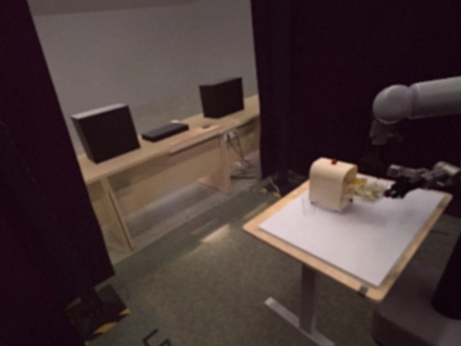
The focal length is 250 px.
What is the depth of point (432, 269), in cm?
132.3
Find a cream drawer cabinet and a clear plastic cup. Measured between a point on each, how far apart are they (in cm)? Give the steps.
Cream drawer cabinet: pixel (333, 174), depth ≈ 109.1 cm
Clear plastic cup: pixel (309, 202), depth ≈ 113.0 cm
Offset across the image ≈ 15.5 cm
Depth offset = 113.0 − 109.1 = 3.9 cm
Total distance = √(offset across the image² + depth offset²) = √(15.5² + 3.9²) = 16.0 cm
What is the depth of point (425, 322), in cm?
110.4
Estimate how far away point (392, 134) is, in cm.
97.8
